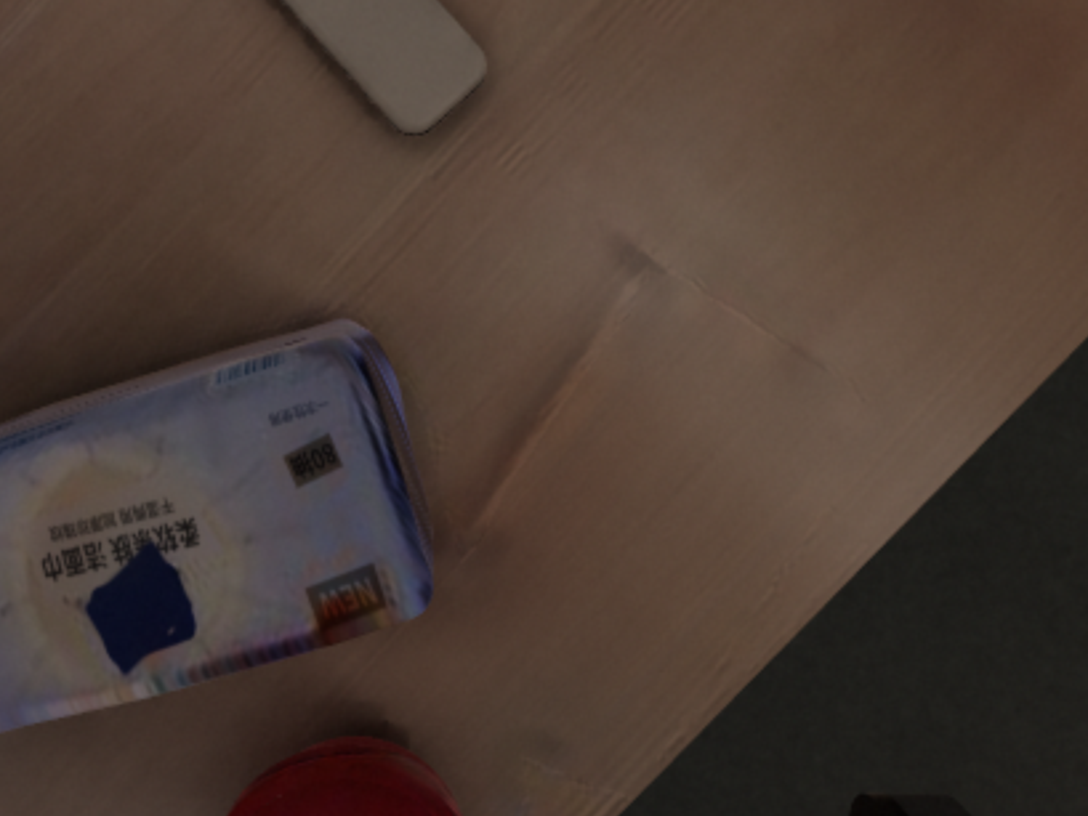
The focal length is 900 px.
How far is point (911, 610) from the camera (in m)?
1.119
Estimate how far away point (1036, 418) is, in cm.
111.2
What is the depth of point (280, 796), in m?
0.330
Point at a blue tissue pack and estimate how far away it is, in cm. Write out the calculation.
Position in the image: (179, 466)
Opposite edges: (66, 398), (174, 690)
Size in the image = √((174 - 66)² + (690 - 398)²) = 311 px
True size ≈ 11.2 cm
Depth = focal length × true size / size in the image = 900 × 11.2 / 311 = 32.4 cm
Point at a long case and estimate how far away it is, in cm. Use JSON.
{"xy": [405, 27], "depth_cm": 35.4}
